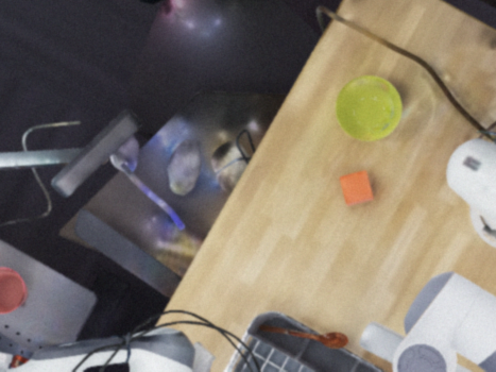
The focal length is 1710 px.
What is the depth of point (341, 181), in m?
3.128
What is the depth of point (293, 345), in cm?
308.8
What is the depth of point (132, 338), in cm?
257.7
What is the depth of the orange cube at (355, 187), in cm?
319.2
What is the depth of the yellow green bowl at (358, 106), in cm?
311.4
